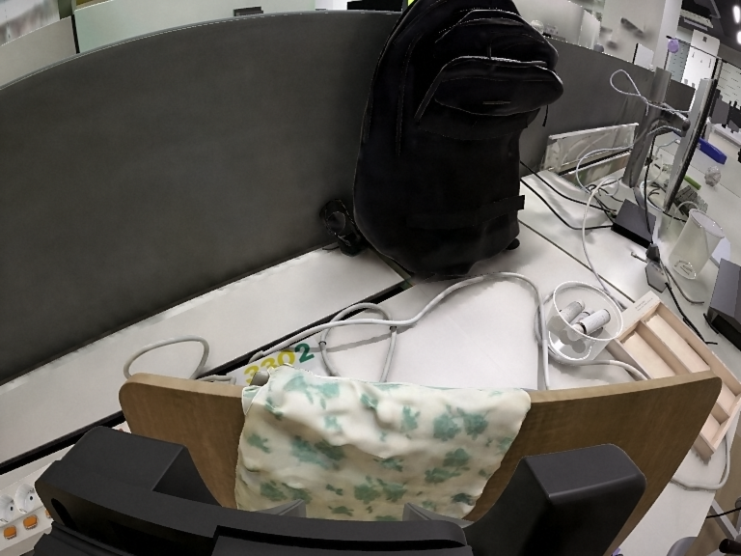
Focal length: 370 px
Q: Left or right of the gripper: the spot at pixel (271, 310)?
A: Left.
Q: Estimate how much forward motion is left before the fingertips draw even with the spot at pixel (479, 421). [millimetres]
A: Roughly 31 millimetres.
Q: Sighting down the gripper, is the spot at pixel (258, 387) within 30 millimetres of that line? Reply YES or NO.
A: NO.
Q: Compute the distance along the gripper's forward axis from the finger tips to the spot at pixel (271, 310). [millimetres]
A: Roughly 406 millimetres.
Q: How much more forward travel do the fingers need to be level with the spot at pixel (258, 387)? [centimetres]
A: Roughly 4.3 centimetres.
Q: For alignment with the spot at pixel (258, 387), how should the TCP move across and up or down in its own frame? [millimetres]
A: 48 millimetres left, then 36 millimetres up.
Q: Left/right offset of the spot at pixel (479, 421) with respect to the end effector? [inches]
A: 2.3 inches right.
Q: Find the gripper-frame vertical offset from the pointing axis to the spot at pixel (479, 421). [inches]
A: 1.0 inches up.
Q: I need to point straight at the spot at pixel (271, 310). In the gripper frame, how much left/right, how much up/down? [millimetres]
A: 139 millimetres left, then 52 millimetres down.
